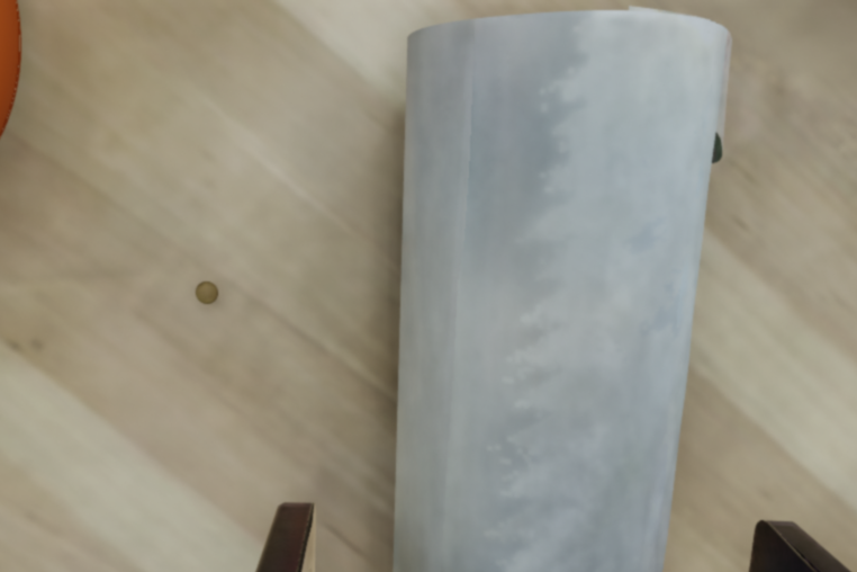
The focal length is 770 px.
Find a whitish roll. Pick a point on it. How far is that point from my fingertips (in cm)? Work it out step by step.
Where the fingertips would meet: at (520, 526), depth ≈ 16.4 cm
Whitish roll: at (582, 247), depth ≈ 12.9 cm
Forward = object depth − fingertip depth = 12.9 − 16.4 = -3.5 cm
Right of the fingertips ≈ 0.5 cm
Down from the fingertips ≈ -5.6 cm
Distance = √(forward² + right² + down²) = √((-3.5)² + 0.5² + (-5.6)²) = 6.6 cm
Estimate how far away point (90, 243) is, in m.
0.186
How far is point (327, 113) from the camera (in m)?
0.180
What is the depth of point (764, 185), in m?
0.182
